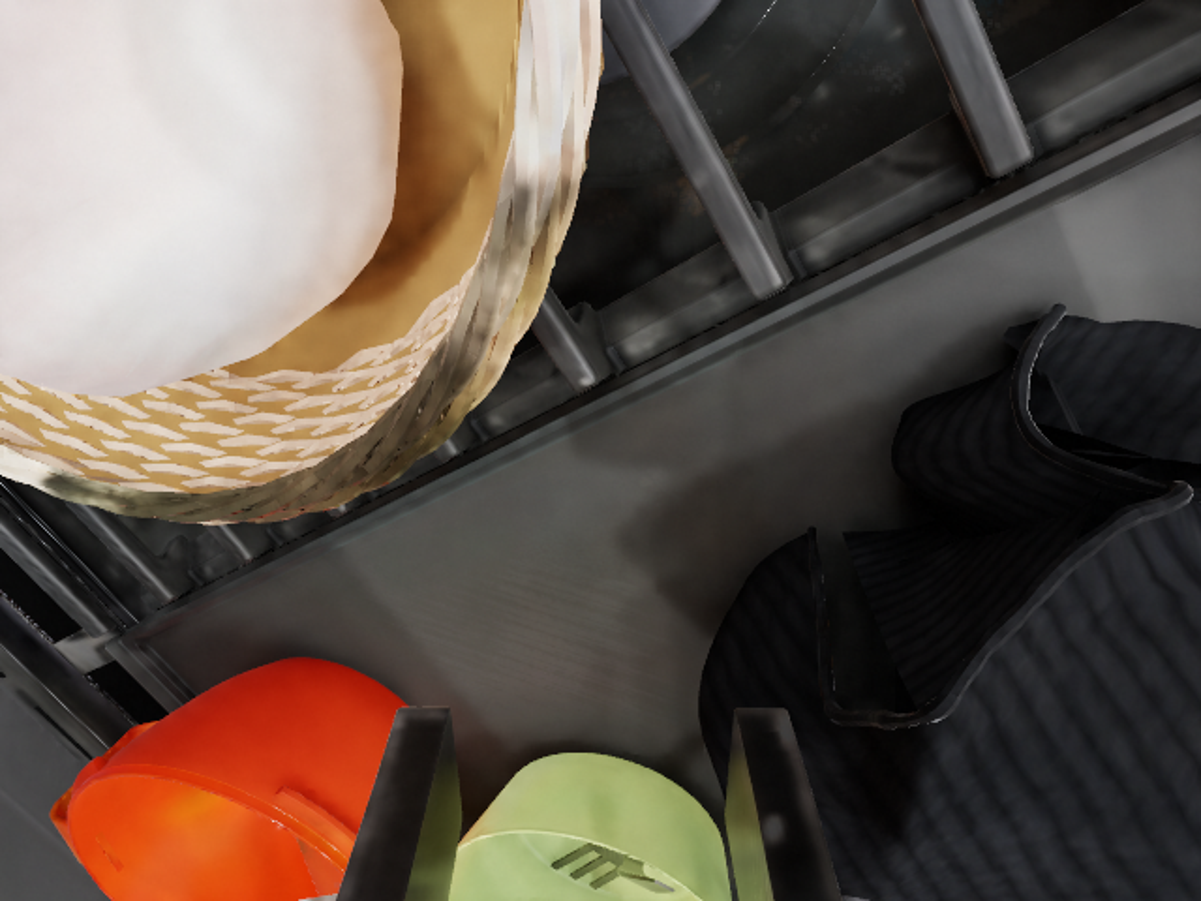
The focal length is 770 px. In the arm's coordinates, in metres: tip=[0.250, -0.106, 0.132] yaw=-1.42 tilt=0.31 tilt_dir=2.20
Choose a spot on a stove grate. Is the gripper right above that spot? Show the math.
Stove grate: pixel (1145, 53)
Spot straight below the gripper: (722, 382)
Error right in the picture ≈ 0.082 m
Error up in the picture ≈ 0.084 m
Picture right, in the arm's axes = (cos(yaw), sin(yaw)) = (cos(-1.42), sin(-1.42)) = (0.150, -0.989)
Picture up, in the arm's axes = (-sin(yaw), cos(yaw)) = (0.989, 0.150)
Move = error right * picture right + error up * picture up = 0.082 * (0.150, -0.989) + 0.084 * (0.989, 0.150) = (0.095, -0.068) m
Target = tip + move = (0.250, -0.106) + (0.095, -0.068) = (0.345, -0.174) m
Length of the move = sqrt(0.095^2 + (-0.068)^2) = 0.117 m
Lined up (within 0.02 m)? 0.117 >= 0.02, so no
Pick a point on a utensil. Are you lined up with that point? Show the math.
Utensil: pixel (637, 868)
Spot straight below the gripper: (722, 382)
Error right in the picture ≈ -0.012 m
Error up in the picture ≈ -0.183 m
Picture right, in the arm's axes = (cos(yaw), sin(yaw)) = (cos(-1.42), sin(-1.42)) = (0.150, -0.989)
Picture up, in the arm's axes = (-sin(yaw), cos(yaw)) = (0.989, 0.150)
Move = error right * picture right + error up * picture up = -0.012 * (0.150, -0.989) + (-0.183) * (0.989, 0.150) = (-0.183, -0.016) m
Target = tip + move = (0.250, -0.106) + (-0.183, -0.016) = (0.067, -0.122) m
Length of the move = sqrt((-0.183)^2 + (-0.016)^2) = 0.184 m
Lined up (within 0.02 m)? 0.184 >= 0.02, so no
